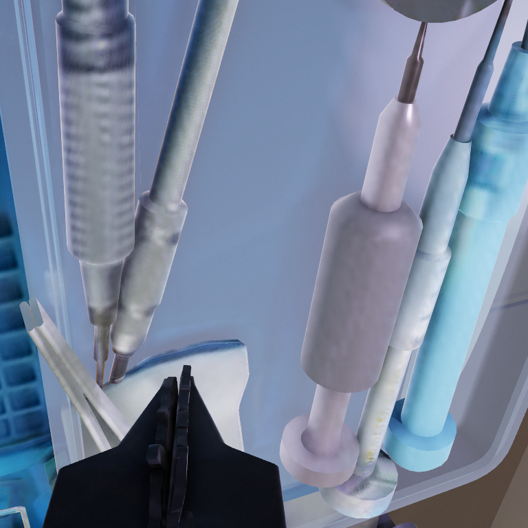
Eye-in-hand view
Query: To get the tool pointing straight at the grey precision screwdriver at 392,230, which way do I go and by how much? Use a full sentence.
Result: 3.9 cm to the right and 1.8 cm up should do it.
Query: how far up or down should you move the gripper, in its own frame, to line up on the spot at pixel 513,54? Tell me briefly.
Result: Shift 4.9 cm up.
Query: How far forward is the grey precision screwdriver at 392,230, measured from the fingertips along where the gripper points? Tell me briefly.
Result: Roughly 2.1 cm ahead of the tips.
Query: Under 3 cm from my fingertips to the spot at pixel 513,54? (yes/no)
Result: no
